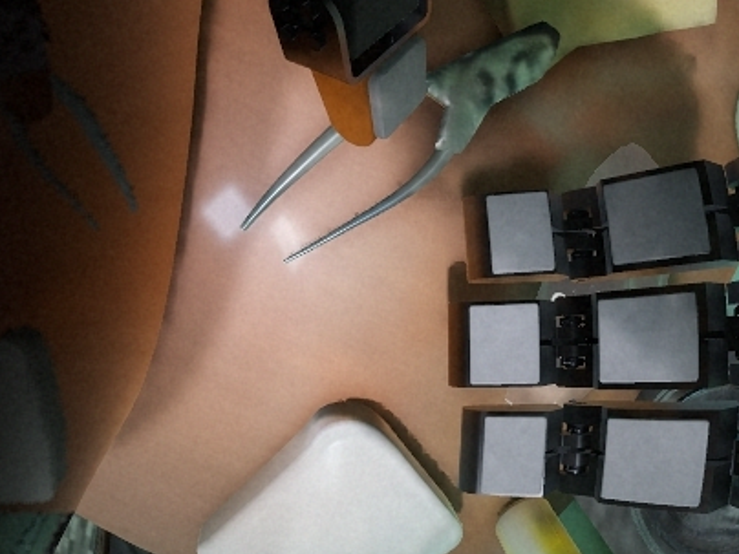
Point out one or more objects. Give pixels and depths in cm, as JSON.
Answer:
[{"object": "small yellow bottle", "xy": [533, 531], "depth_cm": 19.7}, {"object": "pliers", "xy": [522, 64], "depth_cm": 15.1}, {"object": "white rounded square slab", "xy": [321, 487], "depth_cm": 17.5}]

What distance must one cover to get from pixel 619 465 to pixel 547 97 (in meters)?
0.14

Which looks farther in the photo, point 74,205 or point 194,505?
point 194,505

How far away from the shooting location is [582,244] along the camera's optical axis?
13.8 centimetres

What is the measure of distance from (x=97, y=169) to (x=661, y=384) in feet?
0.51

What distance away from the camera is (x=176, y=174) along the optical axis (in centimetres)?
13.1

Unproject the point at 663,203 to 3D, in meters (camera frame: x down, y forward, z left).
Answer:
(-0.023, 0.112, -0.089)

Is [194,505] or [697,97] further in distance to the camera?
[194,505]

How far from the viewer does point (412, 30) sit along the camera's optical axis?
0.330 feet

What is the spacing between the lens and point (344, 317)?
0.595ft

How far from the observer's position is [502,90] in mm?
154

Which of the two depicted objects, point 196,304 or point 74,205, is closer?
point 74,205

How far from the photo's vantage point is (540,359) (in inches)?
5.27

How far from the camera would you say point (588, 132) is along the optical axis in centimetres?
16.9

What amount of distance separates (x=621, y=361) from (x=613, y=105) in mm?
118

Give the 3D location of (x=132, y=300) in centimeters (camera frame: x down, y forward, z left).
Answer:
(0.6, 11.2, 6.7)

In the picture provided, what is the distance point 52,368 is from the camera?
68 millimetres

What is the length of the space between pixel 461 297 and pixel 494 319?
1.82 inches
